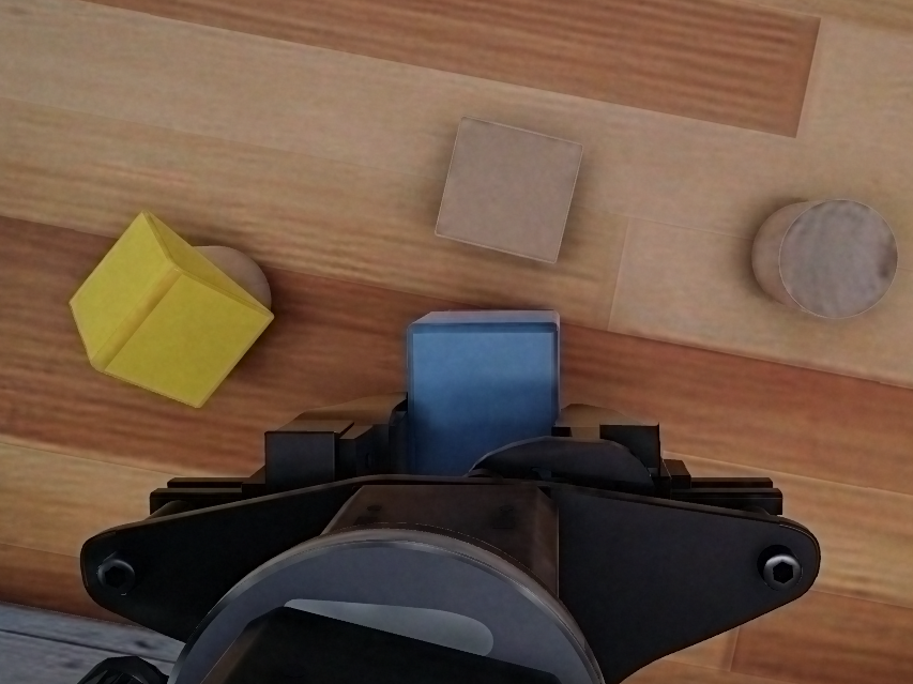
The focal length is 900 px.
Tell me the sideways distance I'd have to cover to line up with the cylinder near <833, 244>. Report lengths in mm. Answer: right 79 millimetres
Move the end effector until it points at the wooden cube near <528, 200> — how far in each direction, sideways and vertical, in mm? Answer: right 7 millimetres and up 52 millimetres
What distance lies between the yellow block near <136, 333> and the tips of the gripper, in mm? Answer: 81 millimetres
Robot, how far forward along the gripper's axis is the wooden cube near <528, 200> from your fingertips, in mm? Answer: 28 millimetres
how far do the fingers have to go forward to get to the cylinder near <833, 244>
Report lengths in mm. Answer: 27 millimetres
